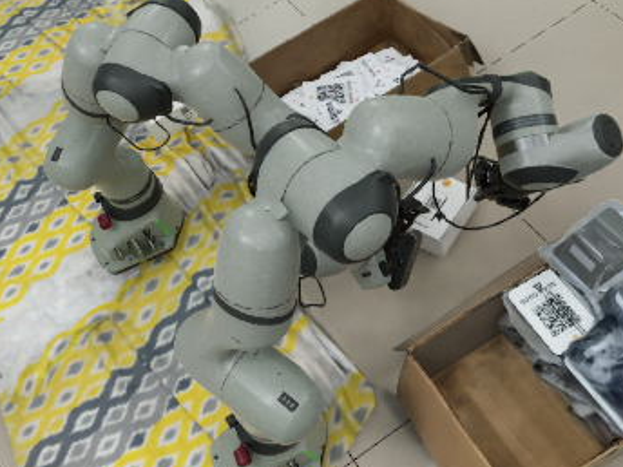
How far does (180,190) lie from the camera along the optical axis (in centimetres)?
166.8

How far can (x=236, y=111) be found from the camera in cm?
101.8

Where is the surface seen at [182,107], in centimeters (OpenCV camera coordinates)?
(-32.6, -31.6, 171.8)

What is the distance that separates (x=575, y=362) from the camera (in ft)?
3.735

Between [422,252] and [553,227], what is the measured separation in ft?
0.914

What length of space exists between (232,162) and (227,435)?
701 mm

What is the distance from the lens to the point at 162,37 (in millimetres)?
1006

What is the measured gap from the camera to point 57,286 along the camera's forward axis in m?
1.586

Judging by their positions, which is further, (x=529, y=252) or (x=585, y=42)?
(x=585, y=42)

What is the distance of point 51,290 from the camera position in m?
1.583

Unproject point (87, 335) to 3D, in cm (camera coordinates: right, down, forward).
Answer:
(-48.8, 22.3, 149.8)

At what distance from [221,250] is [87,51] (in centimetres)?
43.2

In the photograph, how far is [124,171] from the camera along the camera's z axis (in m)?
1.350

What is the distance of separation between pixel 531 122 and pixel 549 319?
1.201 feet

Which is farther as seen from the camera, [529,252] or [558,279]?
[529,252]

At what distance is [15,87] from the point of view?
195.2 centimetres

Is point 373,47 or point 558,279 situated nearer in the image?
point 558,279
